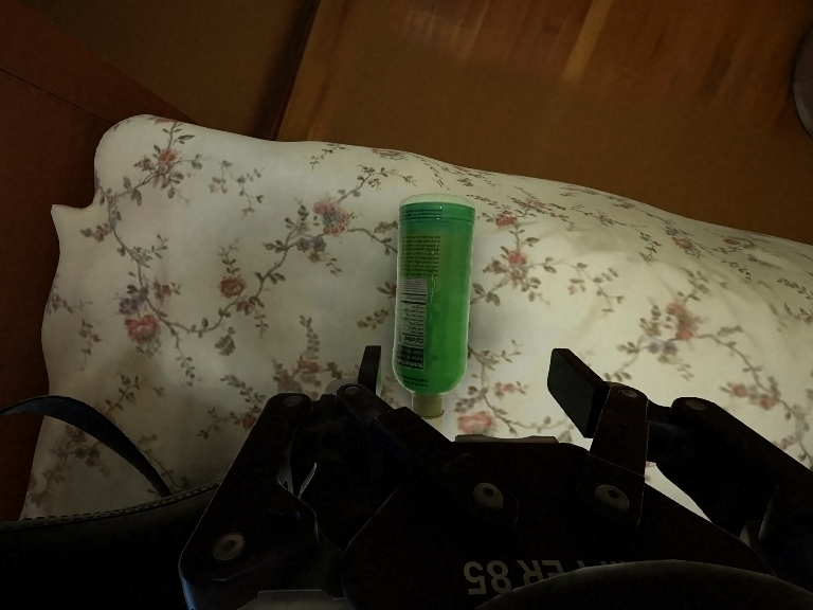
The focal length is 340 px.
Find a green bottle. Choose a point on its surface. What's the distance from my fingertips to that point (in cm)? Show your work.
Where the fingertips would meet: at (462, 356), depth ≈ 17.3 cm
Green bottle: at (432, 357), depth ≈ 27.6 cm
Forward = object depth - fingertip depth = 27.6 - 17.3 = 10.3 cm
Right of the fingertips ≈ -0.7 cm
Down from the fingertips ≈ 1.6 cm
Total distance = sqrt(forward^2 + right^2 + down^2) = sqrt(10.3^2 + (-0.7)^2 + 1.6^2) = 10.4 cm
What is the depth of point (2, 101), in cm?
28.0
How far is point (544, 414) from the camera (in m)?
0.34
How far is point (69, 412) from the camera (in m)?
0.25
